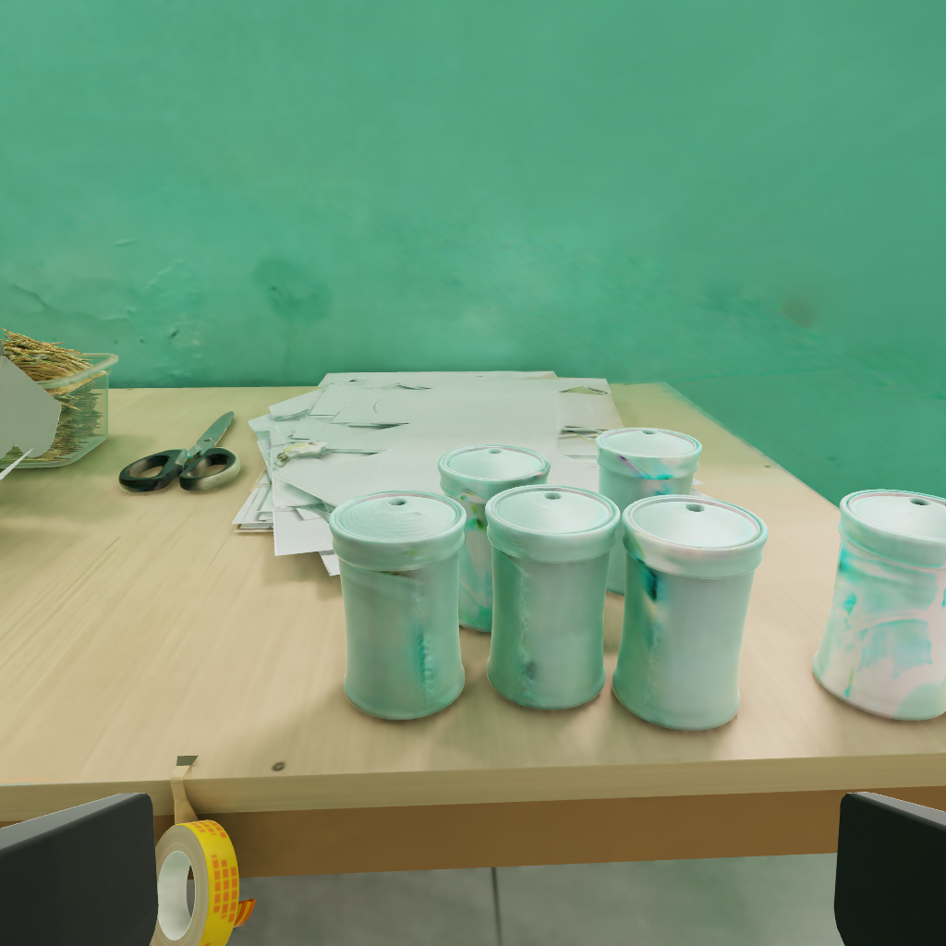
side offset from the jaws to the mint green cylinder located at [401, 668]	left by 29 millimetres
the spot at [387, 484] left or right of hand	left
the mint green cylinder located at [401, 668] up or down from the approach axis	down
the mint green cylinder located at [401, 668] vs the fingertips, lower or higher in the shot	higher
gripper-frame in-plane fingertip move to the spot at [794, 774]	right by 114 millimetres; down by 93 millimetres
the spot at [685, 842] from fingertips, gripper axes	right by 81 millimetres; down by 129 millimetres; forward by 192 millimetres
